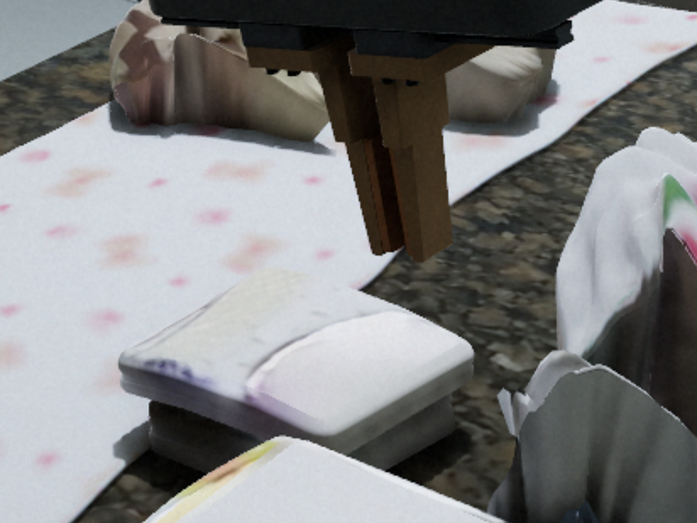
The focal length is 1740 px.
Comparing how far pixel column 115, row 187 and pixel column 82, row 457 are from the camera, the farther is pixel column 115, row 187.
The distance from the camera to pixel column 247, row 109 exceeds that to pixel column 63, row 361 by 19.3cm.
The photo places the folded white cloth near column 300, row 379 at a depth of 67.7cm.
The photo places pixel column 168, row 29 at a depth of 97.7cm.
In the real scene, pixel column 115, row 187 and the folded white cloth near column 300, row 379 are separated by 27.1cm, point to point.
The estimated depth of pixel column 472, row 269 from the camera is 84.4cm.
